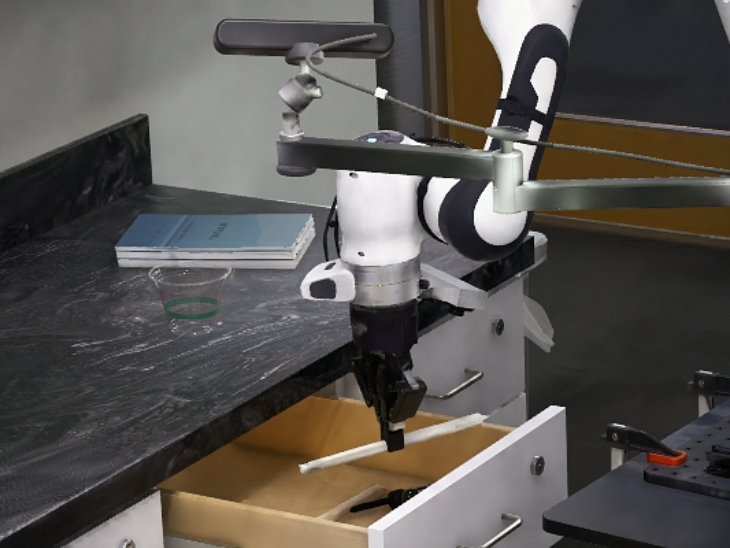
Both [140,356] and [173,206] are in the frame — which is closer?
[140,356]

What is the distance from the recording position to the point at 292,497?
379.3 centimetres

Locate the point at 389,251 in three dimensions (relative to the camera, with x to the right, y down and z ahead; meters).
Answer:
(0.027, -0.024, 3.522)

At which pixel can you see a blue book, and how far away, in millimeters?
(182,233), 4203 millimeters

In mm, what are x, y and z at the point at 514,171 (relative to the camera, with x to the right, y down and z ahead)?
(140, -96, 3054)

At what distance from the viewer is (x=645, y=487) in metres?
3.68

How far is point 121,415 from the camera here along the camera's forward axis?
363.9 cm

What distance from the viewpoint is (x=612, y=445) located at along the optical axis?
12.309 feet

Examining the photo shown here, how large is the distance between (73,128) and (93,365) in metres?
0.65

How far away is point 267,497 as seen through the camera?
3796mm

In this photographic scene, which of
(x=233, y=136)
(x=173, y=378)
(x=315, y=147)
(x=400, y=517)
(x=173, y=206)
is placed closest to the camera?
(x=315, y=147)

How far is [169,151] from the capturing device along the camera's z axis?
457.4 centimetres

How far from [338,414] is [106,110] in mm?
755

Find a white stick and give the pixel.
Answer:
(369, 452)

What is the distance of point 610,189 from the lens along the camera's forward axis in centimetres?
304.6

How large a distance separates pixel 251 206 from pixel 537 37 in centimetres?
99.3

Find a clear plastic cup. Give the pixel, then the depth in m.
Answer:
(185, 299), 3.859 m

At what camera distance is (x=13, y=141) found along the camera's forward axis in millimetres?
4262

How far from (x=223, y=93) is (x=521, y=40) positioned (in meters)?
1.24

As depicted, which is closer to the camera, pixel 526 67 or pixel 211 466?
pixel 526 67
